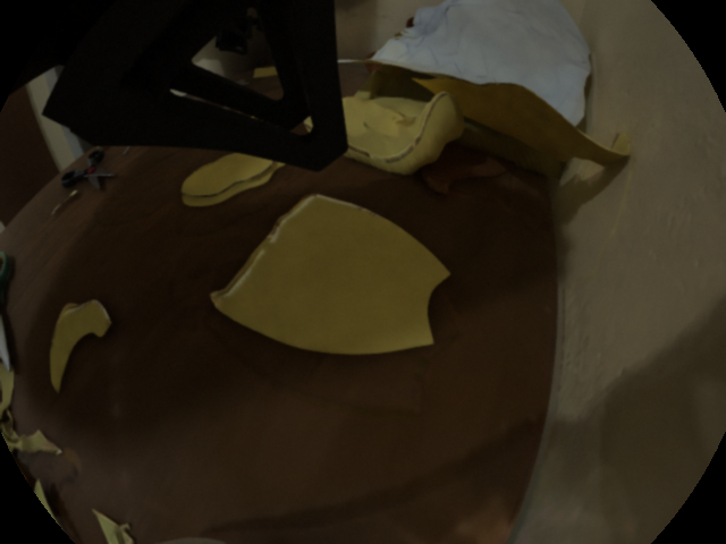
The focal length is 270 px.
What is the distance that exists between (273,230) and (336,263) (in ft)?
0.14

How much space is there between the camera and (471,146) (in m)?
0.24

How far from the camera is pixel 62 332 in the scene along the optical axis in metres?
0.09

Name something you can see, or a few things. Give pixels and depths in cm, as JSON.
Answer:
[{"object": "black handled scissors", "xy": [77, 173], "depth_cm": 17.3}, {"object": "bell shaped cutout", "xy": [363, 271], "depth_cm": 13.7}, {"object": "cloud shaped cutout", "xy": [224, 196], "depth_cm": 16.6}, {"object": "reddish-brown scrap", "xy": [457, 164], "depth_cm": 21.7}, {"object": "yellow crescent cutout", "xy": [81, 315], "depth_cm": 9.8}, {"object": "yellow fabric", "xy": [494, 120], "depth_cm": 19.6}]

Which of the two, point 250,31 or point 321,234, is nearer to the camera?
point 321,234

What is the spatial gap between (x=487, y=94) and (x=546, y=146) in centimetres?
7.2

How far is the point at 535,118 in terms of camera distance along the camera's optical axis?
146 millimetres

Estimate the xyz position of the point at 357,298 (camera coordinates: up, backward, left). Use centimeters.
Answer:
(-1.2, -12.8, 0.2)

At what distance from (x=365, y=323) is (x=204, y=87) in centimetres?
12.5

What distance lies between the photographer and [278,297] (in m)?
0.12

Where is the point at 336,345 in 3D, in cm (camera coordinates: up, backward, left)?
(-3.1, -11.3, 1.1)

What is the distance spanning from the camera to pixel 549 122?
0.462 ft

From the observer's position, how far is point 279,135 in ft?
0.23

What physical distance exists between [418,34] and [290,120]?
12.61 inches

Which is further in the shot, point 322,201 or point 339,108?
point 322,201

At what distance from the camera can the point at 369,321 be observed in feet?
0.40

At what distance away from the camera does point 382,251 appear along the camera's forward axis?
0.482ft

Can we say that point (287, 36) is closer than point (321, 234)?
Yes
